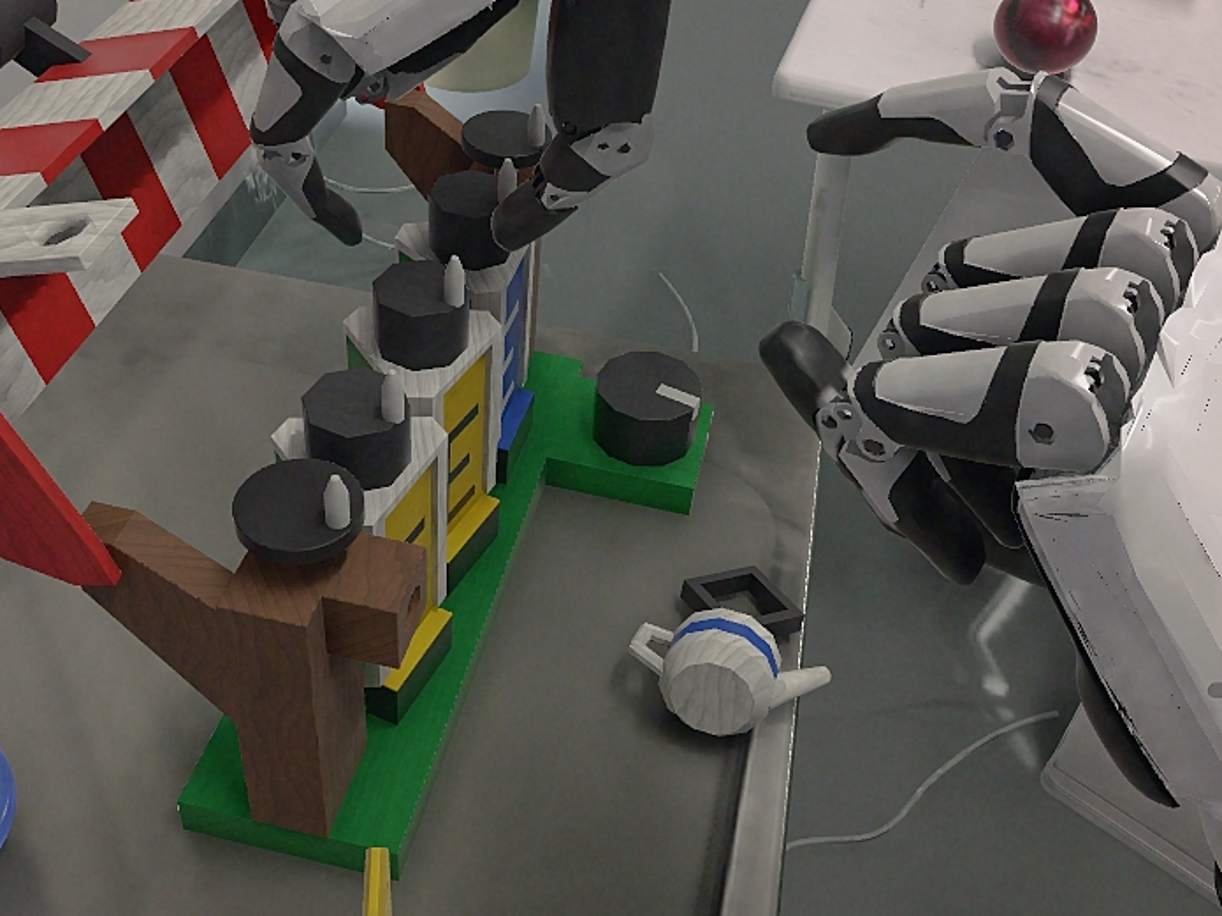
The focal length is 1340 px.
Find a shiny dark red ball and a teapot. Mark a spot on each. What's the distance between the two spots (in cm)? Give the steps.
Shiny dark red ball: at (1045, 43), depth: about 93.7 cm
Teapot: at (702, 683), depth: about 44.3 cm
Gap in the image plane: about 43.4 cm
Depth gap = 93.7 - 44.3 = 49.4 cm
Straight-line distance = sqrt(gap in the image plane^2 + depth gap^2) = sqrt(43.4^2 + 49.4^2) = 65.8 cm
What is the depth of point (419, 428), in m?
0.400
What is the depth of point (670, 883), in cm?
42.1
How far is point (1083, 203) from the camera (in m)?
0.244
